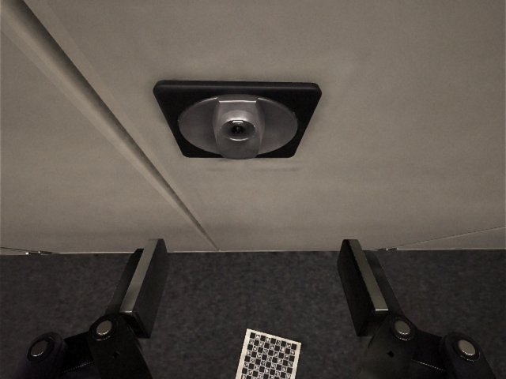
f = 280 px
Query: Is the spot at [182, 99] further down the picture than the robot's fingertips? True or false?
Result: false
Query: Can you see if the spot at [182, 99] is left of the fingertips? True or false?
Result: true
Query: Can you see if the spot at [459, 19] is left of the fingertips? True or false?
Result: false
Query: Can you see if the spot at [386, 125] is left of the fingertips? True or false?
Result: false
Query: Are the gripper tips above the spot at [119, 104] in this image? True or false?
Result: false
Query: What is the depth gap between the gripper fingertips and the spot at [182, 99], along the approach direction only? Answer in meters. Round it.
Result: approximately 0.04 meters
